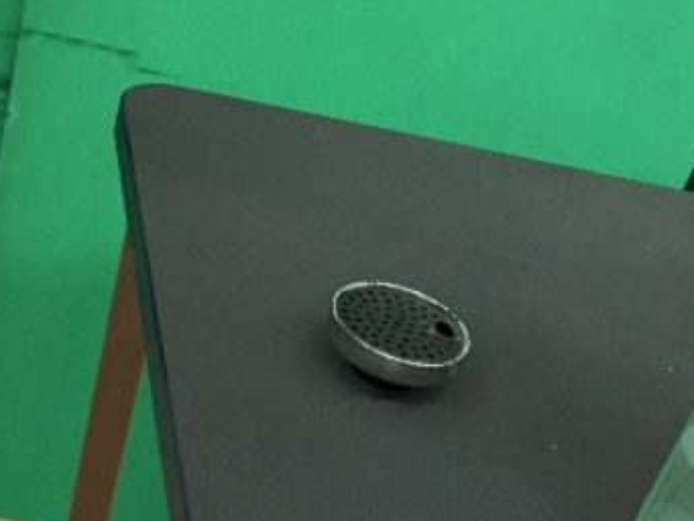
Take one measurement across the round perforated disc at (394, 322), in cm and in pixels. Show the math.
True size ≈ 8.2 cm
Edge pixels: (336, 303), (462, 345)
Apparent size = √((462 - 336)² + (345 - 303)²) = 133 px
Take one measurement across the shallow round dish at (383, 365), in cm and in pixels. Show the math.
True size ≈ 8.4 cm
Edge pixels: (329, 317), (461, 361)
Apparent size = √((461 - 329)² + (361 - 317)²) = 139 px
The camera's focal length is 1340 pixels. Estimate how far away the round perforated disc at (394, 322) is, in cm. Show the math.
Depth = focal length · true size / apparent size = 1340 · 8.2 / 133 = 82.6 cm
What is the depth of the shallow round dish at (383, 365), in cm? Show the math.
Depth = focal length · true size / apparent size = 1340 · 8.4 / 139 = 81.0 cm
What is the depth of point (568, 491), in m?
0.806
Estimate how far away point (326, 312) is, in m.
0.883
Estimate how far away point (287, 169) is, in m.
1.037
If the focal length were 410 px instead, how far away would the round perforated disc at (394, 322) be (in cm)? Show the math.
Depth = focal length · true size / apparent size = 410 · 8.2 / 133 = 25.3 cm
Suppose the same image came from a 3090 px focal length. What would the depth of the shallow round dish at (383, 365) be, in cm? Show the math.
Depth = focal length · true size / apparent size = 3090 · 8.4 / 139 = 186.7 cm
